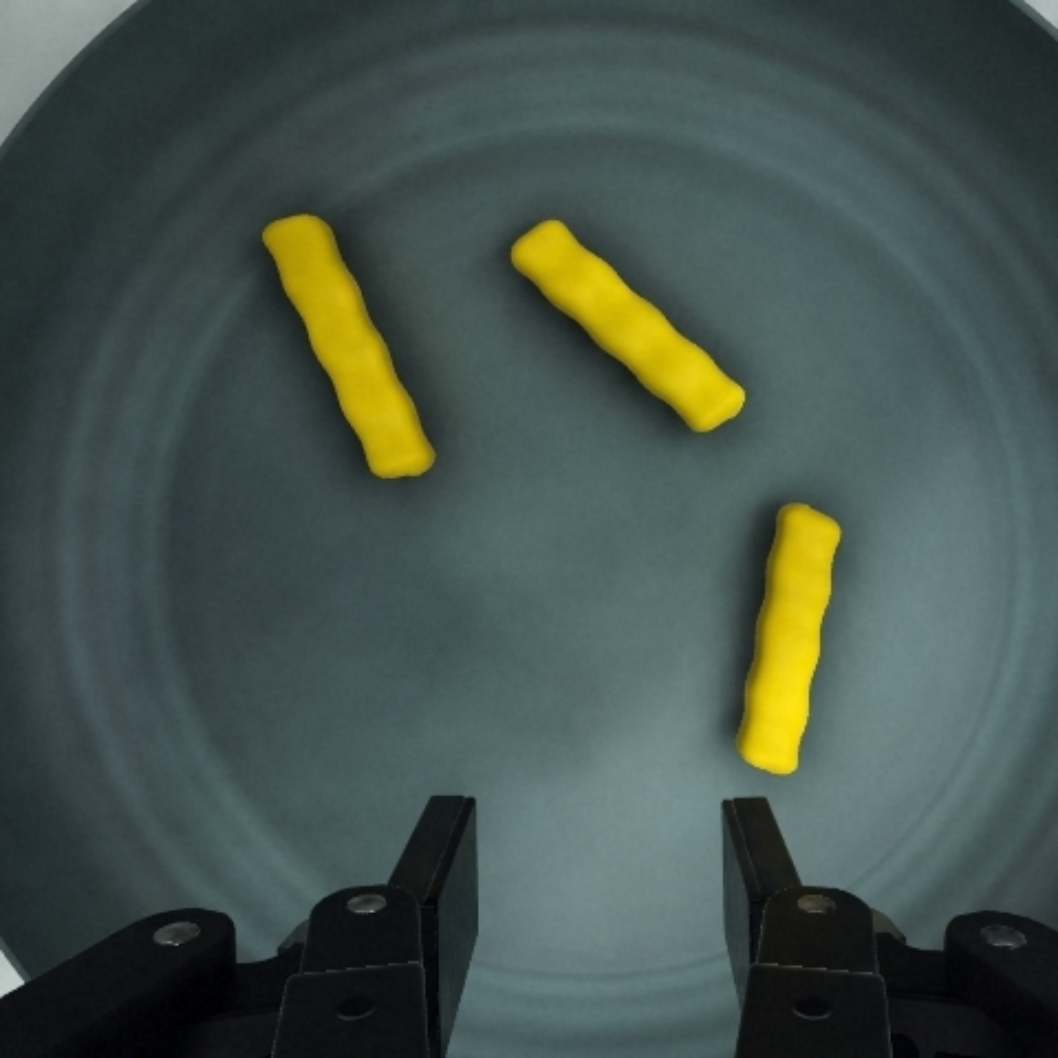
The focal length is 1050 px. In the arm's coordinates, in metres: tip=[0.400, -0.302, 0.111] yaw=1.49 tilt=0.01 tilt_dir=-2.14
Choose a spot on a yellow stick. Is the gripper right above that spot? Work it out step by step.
Yellow stick: at (807, 569)
Going straight down, the gripper lands at: (606, 747)
Offset right in the image ≈ 0.039 m
Offset up in the image ≈ 0.039 m
Image right, in the arm's axes = (cos(yaw), sin(yaw)) = (cos(1.49), sin(1.49)) = (0.081, 0.997)
Image up, in the arm's axes = (-sin(yaw), cos(yaw)) = (-0.997, 0.081)
Move = offset right · image right + offset up · image up = 0.039 · (0.081, 0.997) + 0.039 · (-0.997, 0.081) = (-0.036, 0.042) m
New position = tip + move = (0.400, -0.302) + (-0.036, 0.042) = (0.364, -0.260) m
Distance to move = √((-0.036)² + 0.042²) = 0.055 m
Lined up (within 0.02 m)? 0.055 ≥ 0.02, so no
